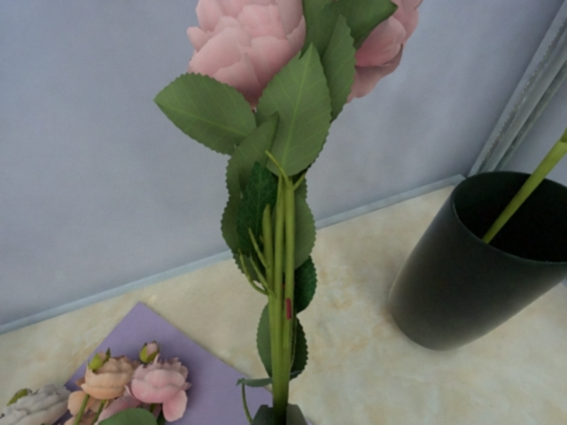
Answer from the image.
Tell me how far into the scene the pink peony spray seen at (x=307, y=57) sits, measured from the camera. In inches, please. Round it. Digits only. 3
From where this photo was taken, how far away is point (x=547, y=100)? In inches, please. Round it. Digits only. 12
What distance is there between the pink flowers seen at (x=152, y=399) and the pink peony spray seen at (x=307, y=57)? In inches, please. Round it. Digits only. 14
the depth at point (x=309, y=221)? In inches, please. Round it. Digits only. 5
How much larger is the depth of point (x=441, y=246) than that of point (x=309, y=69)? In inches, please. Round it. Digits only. 3
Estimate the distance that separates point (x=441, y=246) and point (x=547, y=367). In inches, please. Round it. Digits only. 9
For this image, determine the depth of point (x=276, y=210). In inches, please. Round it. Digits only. 4
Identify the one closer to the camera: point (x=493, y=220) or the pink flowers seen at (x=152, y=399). point (x=493, y=220)
